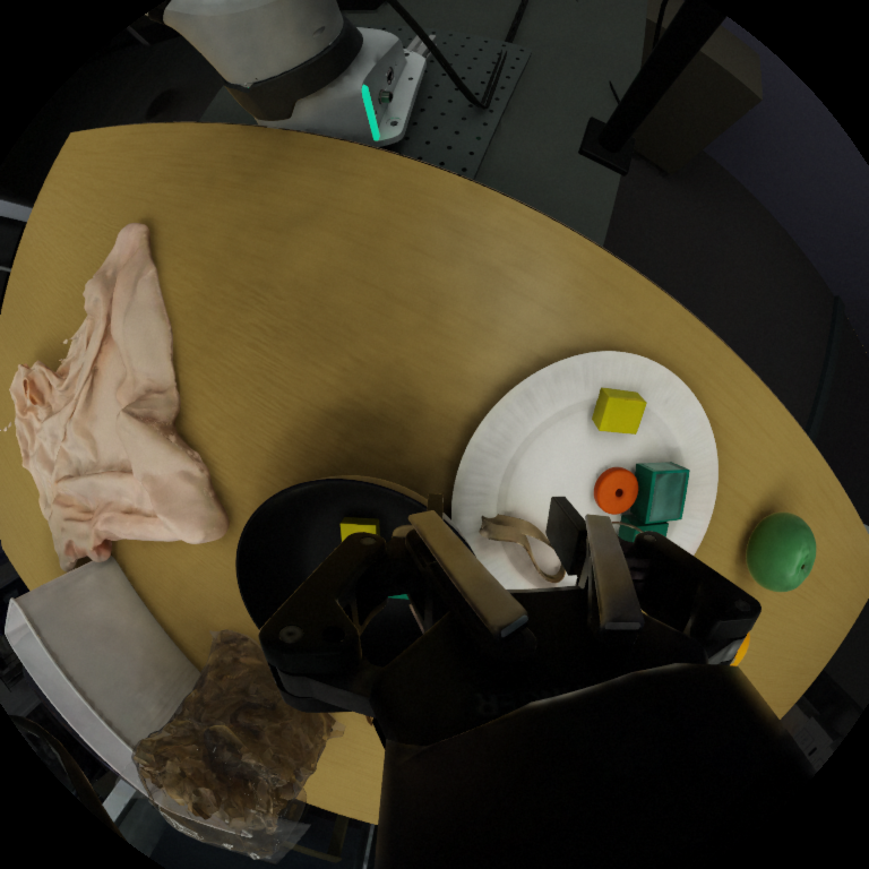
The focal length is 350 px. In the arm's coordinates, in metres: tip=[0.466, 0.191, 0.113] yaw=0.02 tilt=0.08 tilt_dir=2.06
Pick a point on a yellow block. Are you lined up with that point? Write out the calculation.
Yellow block: pixel (622, 404)
Spot straight below the gripper: (483, 474)
Offset right in the picture ≈ 0.092 m
Offset up in the picture ≈ 0.053 m
Picture right, in the arm's axes = (cos(yaw), sin(yaw)) = (cos(0.02), sin(0.02)) = (1.000, 0.020)
Picture up, in the arm's axes = (-sin(yaw), cos(yaw)) = (-0.020, 1.000)
Move = offset right × picture right + offset up × picture up = 0.092 × (1.000, 0.020) + 0.053 × (-0.020, 1.000) = (0.091, 0.055) m
Target = tip + move = (0.466, 0.191) + (0.091, 0.055) = (0.557, 0.246) m
Length of the move = √(0.091² + 0.055²) = 0.106 m
Lined up (within 0.02 m)? 0.106 ≥ 0.02, so no
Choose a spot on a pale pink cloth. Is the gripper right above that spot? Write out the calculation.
Pale pink cloth: pixel (92, 475)
Spot straight below the gripper: (483, 474)
Offset right in the picture ≈ -0.390 m
Offset up in the picture ≈ -0.030 m
Picture right, in the arm's axes = (cos(yaw), sin(yaw)) = (cos(0.02), sin(0.02)) = (1.000, 0.020)
Picture up, in the arm's axes = (-sin(yaw), cos(yaw)) = (-0.020, 1.000)
Move = offset right × picture right + offset up × picture up = -0.390 × (1.000, 0.020) + (-0.030) × (-0.020, 1.000) = (-0.389, -0.038) m
Target = tip + move = (0.466, 0.191) + (-0.389, -0.038) = (0.077, 0.153) m
Length of the move = √((-0.389)² + (-0.038)²) = 0.391 m
Lined up (within 0.02 m)? 0.391 ≥ 0.02, so no
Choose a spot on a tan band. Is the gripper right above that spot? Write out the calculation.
Tan band: pixel (506, 526)
Spot straight below the gripper: (483, 474)
Offset right in the picture ≈ 0.018 m
Offset up in the picture ≈ -0.037 m
Picture right, in the arm's axes = (cos(yaw), sin(yaw)) = (cos(0.02), sin(0.02)) = (1.000, 0.020)
Picture up, in the arm's axes = (-sin(yaw), cos(yaw)) = (-0.020, 1.000)
Move = offset right × picture right + offset up × picture up = 0.018 × (1.000, 0.020) + (-0.037) × (-0.020, 1.000) = (0.019, -0.037) m
Target = tip + move = (0.466, 0.191) + (0.019, -0.037) = (0.485, 0.154) m
Length of the move = √(0.019² + (-0.037)²) = 0.042 m
Lined up (within 0.02 m)? 0.042 ≥ 0.02, so no
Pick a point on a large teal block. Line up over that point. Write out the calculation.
Large teal block: pixel (667, 502)
Spot straight below the gripper: (483, 474)
Offset right in the picture ≈ 0.141 m
Offset up in the picture ≈ -0.016 m
Picture right, in the arm's axes = (cos(yaw), sin(yaw)) = (cos(0.02), sin(0.02)) = (1.000, 0.020)
Picture up, in the arm's axes = (-sin(yaw), cos(yaw)) = (-0.020, 1.000)
Move = offset right × picture right + offset up × picture up = 0.141 × (1.000, 0.020) + (-0.016) × (-0.020, 1.000) = (0.141, -0.013) m
Target = tip + move = (0.466, 0.191) + (0.141, -0.013) = (0.607, 0.178) m
Length of the move = √(0.141² + (-0.013)²) = 0.142 m
Lined up to begin with (within 0.02 m)? 0.142 ≥ 0.02, so no
